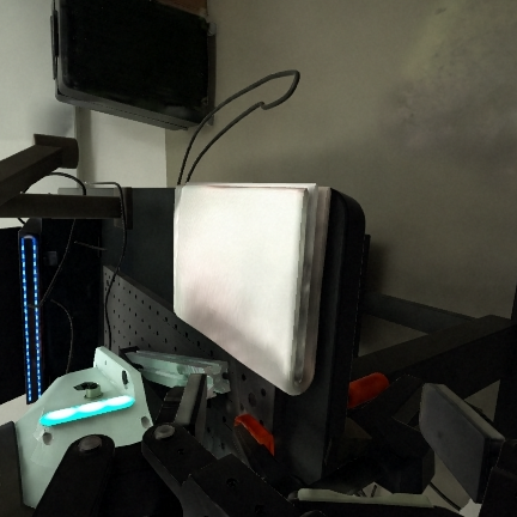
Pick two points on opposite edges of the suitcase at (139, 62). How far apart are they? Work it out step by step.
Physical size ≈ 63.6 cm
Opposite edges: (51, 54), (208, 69)
Apparent size = √((208 - 51)² + (69 - 54)²) = 158 px
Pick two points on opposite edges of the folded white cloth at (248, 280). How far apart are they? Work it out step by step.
Physical size ≈ 12.7 cm
Opposite edges: (244, 364), (253, 183)
Apparent size = √((253 - 244)² + (364 - 183)²) = 181 px
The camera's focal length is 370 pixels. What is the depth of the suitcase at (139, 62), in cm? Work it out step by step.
Depth = focal length · physical size / apparent size = 370 · 63.6 / 158 = 148.9 cm
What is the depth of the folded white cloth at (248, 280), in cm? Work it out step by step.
Depth = focal length · physical size / apparent size = 370 · 12.7 / 181 = 26.0 cm
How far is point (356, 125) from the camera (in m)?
1.104
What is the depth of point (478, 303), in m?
0.854
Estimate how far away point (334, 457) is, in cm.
23.9
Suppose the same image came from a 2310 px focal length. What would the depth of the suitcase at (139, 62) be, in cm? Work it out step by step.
Depth = focal length · physical size / apparent size = 2310 · 63.6 / 158 = 929.8 cm
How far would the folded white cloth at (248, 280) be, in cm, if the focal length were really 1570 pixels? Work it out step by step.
Depth = focal length · physical size / apparent size = 1570 · 12.7 / 181 = 110.2 cm
